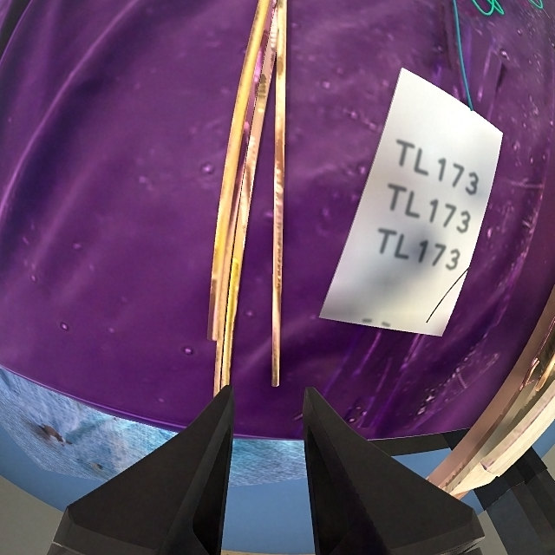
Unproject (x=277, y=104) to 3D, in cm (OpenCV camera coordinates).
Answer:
(0.0, -6.7, 9.6)

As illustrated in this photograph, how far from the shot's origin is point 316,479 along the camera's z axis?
0.249 ft

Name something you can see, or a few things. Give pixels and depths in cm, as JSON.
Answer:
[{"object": "thin bamboo stick", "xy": [221, 235], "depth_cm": 11.5}, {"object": "pale wooden board", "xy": [496, 460], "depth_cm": 12.9}, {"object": "white paper label", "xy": [401, 251], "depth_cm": 12.2}]

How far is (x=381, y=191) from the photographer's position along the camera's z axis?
0.368ft

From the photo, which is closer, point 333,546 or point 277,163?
point 333,546

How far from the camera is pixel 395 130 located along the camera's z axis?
0.337 ft

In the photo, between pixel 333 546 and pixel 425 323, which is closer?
pixel 333 546

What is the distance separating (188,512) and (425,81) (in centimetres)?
16.7

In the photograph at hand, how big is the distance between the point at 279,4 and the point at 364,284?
132 mm

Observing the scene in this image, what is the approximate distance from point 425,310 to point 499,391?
0.130 m

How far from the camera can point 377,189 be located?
112 mm

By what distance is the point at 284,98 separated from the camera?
0.314ft

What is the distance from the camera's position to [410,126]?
0.335 ft

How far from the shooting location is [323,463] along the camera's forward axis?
0.262ft

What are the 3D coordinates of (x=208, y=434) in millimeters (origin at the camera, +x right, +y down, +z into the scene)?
(-17, 39, 62)

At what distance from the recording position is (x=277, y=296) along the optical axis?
125mm

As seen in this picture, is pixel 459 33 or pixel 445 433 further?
pixel 445 433

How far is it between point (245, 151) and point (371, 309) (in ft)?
0.300
